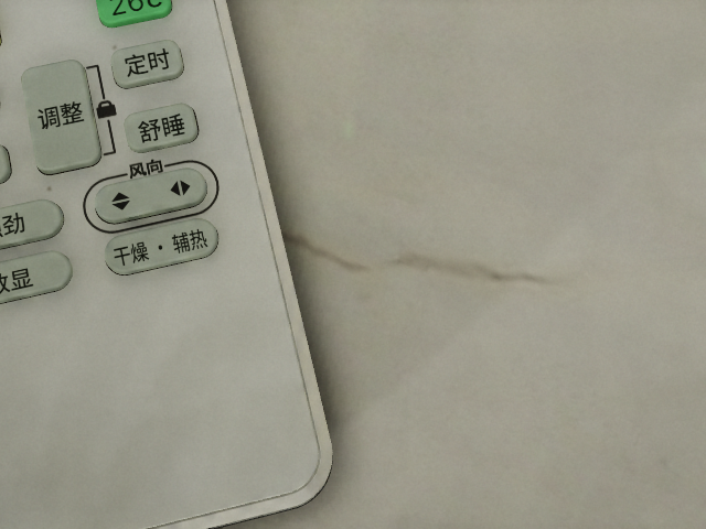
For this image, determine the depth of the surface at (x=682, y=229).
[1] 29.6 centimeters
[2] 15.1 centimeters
2
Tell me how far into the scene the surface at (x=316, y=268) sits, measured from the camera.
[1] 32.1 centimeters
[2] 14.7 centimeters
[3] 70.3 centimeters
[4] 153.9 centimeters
2
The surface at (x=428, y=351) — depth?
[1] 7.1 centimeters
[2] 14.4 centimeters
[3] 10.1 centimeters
2
